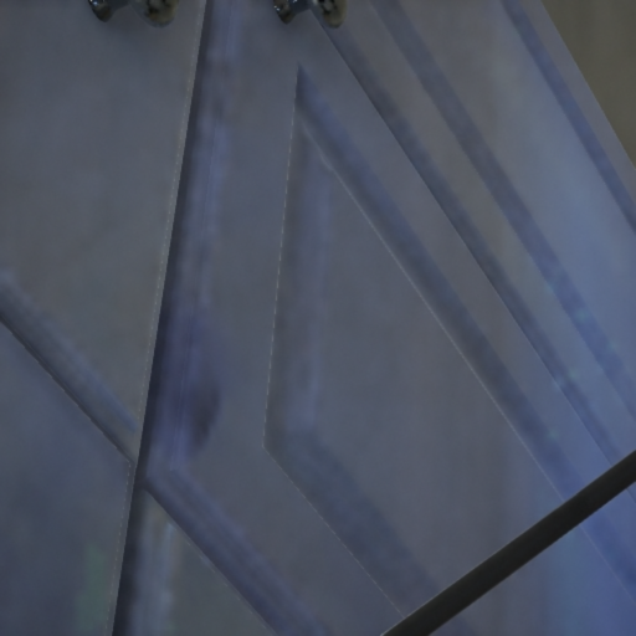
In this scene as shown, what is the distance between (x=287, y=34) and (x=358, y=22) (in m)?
0.100

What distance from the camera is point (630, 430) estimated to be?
47.93 inches

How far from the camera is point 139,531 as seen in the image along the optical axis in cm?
65.8

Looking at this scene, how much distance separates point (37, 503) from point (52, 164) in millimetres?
127

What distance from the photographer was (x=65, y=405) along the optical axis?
0.628 meters

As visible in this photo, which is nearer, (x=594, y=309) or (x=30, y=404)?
(x=30, y=404)

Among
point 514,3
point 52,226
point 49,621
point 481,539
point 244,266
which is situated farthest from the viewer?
point 514,3

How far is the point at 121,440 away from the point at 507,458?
36.8cm

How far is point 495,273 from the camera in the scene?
108.2cm

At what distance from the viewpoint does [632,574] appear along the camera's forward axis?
1.144 metres

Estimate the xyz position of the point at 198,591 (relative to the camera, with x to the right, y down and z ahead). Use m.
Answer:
(-0.039, 0.089, 0.668)

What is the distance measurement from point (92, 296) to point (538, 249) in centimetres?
54.7

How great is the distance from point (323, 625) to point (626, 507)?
1.465ft

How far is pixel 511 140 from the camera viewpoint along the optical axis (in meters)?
1.178

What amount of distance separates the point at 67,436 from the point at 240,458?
115 millimetres

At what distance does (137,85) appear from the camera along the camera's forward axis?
29.36 inches

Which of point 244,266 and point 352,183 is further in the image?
point 352,183

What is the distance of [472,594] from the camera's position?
22.2 centimetres

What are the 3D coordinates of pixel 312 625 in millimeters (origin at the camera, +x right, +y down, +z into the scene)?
(-2, 112, 742)

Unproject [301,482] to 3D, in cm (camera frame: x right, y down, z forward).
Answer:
(-0.6, 6.3, 78.4)

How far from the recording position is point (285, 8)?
2.948 feet

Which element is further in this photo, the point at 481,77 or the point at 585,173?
the point at 585,173

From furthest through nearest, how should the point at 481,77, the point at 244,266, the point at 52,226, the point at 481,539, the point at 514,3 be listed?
the point at 514,3, the point at 481,77, the point at 481,539, the point at 244,266, the point at 52,226
